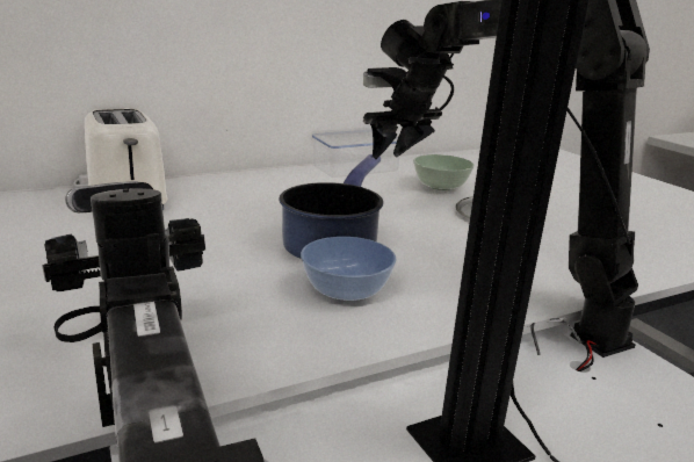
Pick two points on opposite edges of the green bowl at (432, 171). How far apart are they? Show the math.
Actual span ≈ 11.9 cm
Opposite edges: (415, 172), (471, 172)
Span in the image = 471 - 415 = 56 px
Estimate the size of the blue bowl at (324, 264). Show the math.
Actual span ≈ 12.1 cm
Opposite edges: (304, 268), (393, 268)
Span in the image = 393 - 304 = 89 px
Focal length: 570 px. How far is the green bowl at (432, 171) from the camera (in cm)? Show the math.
Depth = focal length × actual span / span in the image = 570 × 11.9 / 56 = 121.1 cm
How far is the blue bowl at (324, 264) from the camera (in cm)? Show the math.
Depth = focal length × actual span / span in the image = 570 × 12.1 / 89 = 77.5 cm
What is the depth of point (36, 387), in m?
0.609
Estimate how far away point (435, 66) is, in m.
0.882
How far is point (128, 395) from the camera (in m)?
0.337
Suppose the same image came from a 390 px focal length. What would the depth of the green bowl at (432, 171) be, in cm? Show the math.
Depth = focal length × actual span / span in the image = 390 × 11.9 / 56 = 82.9 cm
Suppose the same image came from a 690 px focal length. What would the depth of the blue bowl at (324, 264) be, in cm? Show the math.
Depth = focal length × actual span / span in the image = 690 × 12.1 / 89 = 93.8 cm
